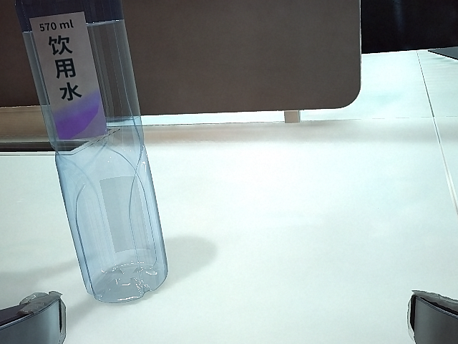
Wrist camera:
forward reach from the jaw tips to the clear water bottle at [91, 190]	187 mm
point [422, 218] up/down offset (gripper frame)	down by 36 mm
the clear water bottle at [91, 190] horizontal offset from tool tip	left by 86 mm
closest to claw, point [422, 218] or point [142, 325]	point [142, 325]
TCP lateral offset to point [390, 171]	right by 174 mm
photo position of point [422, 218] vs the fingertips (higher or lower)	higher
